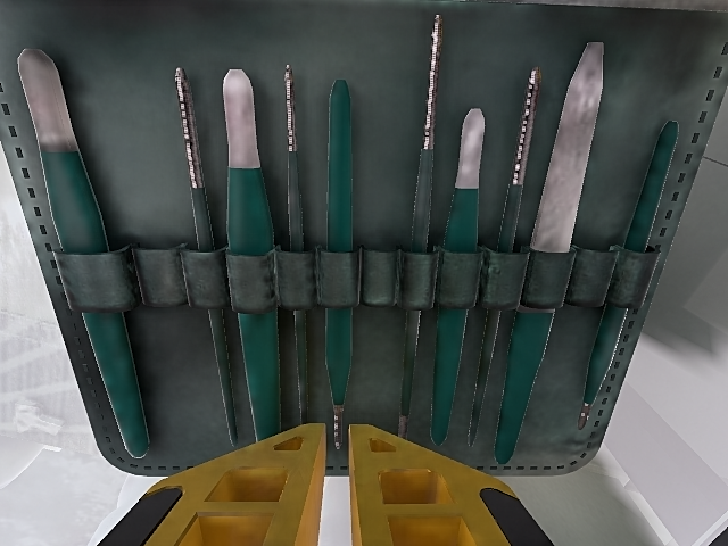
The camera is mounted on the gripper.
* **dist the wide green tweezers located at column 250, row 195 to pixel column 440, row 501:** 2.5in
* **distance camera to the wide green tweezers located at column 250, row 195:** 2.9in
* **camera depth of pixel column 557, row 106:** 2.9in
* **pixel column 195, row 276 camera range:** 3.1in
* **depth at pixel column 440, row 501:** 2.7in
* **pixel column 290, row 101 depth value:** 2.7in
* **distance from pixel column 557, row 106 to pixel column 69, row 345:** 4.5in
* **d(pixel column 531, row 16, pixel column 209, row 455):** 4.7in
